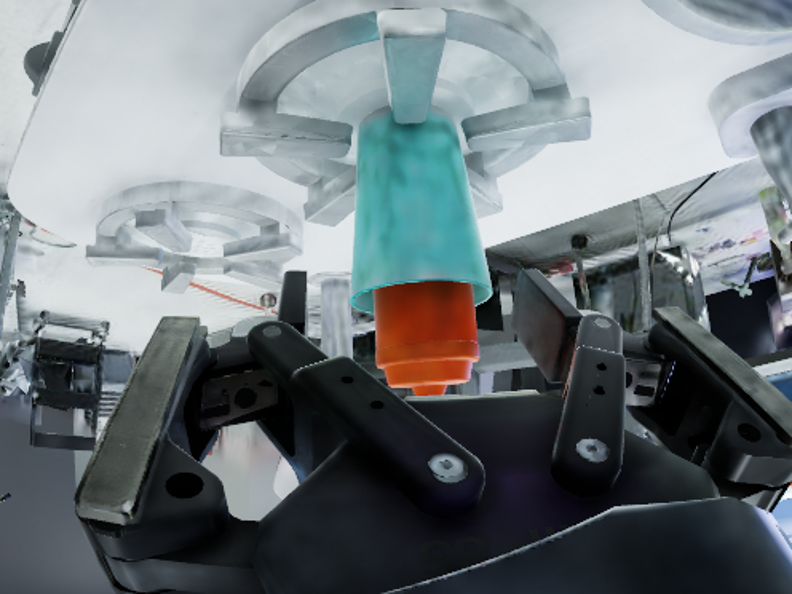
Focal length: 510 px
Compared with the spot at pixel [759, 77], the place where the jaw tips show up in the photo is lower.
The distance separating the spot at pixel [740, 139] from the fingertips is 18 cm.
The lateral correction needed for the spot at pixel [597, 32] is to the right.
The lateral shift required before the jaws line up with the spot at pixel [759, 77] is 15 cm right.
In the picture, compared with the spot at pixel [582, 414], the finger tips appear higher.
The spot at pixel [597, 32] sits 15 cm from the camera.
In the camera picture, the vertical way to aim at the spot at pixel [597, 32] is up.
